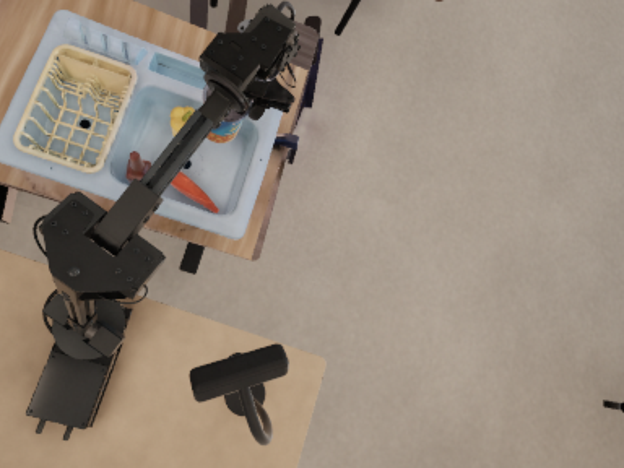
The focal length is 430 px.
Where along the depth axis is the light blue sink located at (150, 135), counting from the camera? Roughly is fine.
around 70 centimetres
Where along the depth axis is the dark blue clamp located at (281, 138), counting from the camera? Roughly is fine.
around 76 centimetres
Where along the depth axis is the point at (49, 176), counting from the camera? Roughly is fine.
around 59 centimetres
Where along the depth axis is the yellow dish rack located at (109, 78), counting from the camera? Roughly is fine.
around 64 centimetres
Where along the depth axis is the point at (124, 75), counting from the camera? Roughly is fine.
around 66 centimetres
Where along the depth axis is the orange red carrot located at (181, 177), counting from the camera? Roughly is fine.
around 68 centimetres
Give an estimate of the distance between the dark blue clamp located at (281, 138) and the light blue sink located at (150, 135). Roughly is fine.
around 23 centimetres
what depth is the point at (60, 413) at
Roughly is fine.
around 59 centimetres
